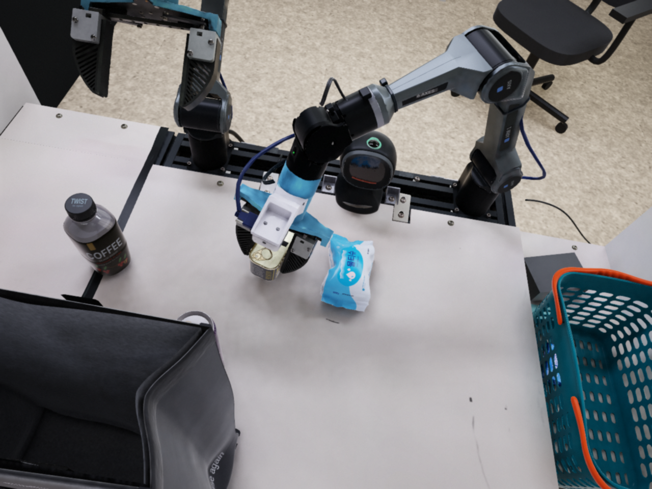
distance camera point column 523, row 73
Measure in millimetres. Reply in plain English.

The distance between the camera and point column 523, row 73 comes out to 582 millimetres.

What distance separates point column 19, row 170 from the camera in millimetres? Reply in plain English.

The estimated depth of point column 19, row 170 from the camera is 859 millimetres.

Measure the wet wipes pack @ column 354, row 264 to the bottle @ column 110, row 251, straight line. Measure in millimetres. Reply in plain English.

The direct distance between the wet wipes pack @ column 354, row 264 and the bottle @ column 110, row 251 works out to 397 millimetres.

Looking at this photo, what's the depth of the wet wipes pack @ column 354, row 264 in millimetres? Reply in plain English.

The wet wipes pack @ column 354, row 264 lies at roughly 760 millimetres from the camera.

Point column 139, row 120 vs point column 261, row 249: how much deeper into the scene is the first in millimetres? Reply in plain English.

Relative to point column 261, row 249, point column 139, row 120 is further back by 1331 millimetres.

